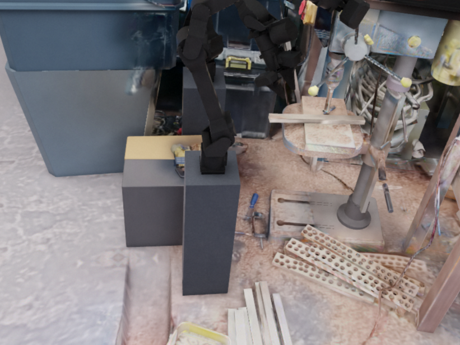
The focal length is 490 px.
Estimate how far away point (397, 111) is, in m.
1.449
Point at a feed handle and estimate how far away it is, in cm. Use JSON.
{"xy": [358, 45], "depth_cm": 128.1}
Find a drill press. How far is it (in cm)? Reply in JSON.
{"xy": [407, 21], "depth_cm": 128.5}
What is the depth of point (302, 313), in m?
1.512
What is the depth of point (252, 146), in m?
2.132
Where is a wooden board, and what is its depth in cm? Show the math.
Location: (327, 139)
Opposite edges: (304, 138), (353, 139)
Size in the image = √((353 - 304)² + (139 - 138)²) = 49 px
True size ≈ 15.2 cm
Depth = focal length · true size / size in the image = 490 · 15.2 / 49 = 152.0 cm
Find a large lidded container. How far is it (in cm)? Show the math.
Location: (103, 21)
Opposite edges: (6, 63), (170, 68)
Size in the image = √((170 - 6)² + (68 - 63)²) = 164 px
True size ≈ 51.7 cm
Depth = focal length · true size / size in the image = 490 · 51.7 / 164 = 154.5 cm
